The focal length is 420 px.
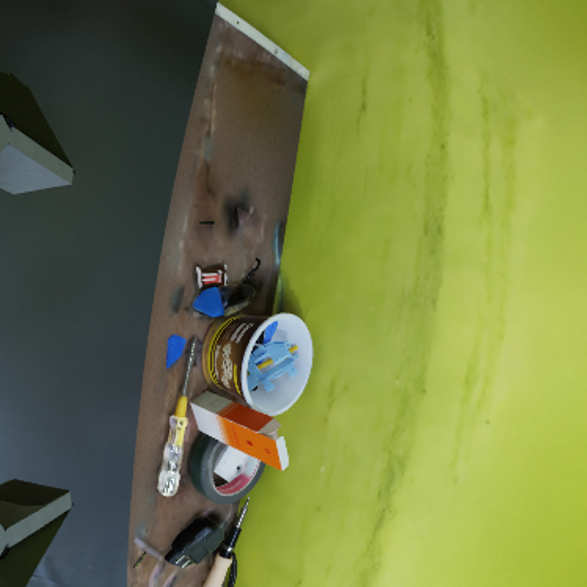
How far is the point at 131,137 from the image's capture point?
349 millimetres

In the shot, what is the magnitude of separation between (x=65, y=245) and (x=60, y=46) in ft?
0.578

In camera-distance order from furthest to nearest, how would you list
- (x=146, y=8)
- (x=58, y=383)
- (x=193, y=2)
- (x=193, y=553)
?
(x=193, y=553)
(x=193, y=2)
(x=146, y=8)
(x=58, y=383)

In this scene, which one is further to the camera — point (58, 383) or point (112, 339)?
point (112, 339)

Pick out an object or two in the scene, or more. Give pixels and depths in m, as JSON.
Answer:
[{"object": "screwdriver", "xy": [170, 462], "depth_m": 0.402}, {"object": "black charger", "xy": [189, 551], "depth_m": 0.421}, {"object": "tape roll", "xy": [204, 459], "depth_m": 0.435}, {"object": "small orange white box", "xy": [240, 419], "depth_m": 0.396}]

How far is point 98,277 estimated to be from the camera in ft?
1.112

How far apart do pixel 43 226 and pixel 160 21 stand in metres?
0.241

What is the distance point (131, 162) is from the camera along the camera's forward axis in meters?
0.353

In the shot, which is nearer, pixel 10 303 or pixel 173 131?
pixel 10 303

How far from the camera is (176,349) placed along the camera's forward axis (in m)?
0.414

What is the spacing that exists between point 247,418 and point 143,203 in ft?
0.745

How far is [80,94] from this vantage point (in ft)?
0.996

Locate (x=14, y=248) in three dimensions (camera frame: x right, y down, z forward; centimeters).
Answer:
(-21.4, -3.7, 27.7)

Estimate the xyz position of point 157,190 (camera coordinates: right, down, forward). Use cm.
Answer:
(-12.7, -9.8, 37.9)

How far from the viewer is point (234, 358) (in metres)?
0.416

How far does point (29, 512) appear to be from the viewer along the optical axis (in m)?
0.096

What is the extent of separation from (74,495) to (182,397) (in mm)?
150

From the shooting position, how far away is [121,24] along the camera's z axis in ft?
1.052
